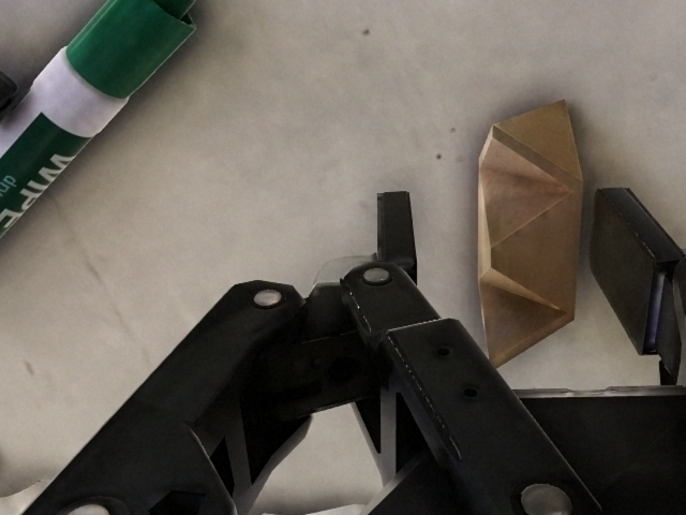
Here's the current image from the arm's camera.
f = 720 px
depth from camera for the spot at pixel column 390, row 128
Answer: 18 centimetres
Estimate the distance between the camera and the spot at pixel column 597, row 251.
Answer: 16 centimetres
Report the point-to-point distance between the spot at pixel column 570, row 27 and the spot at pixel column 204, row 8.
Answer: 9 centimetres
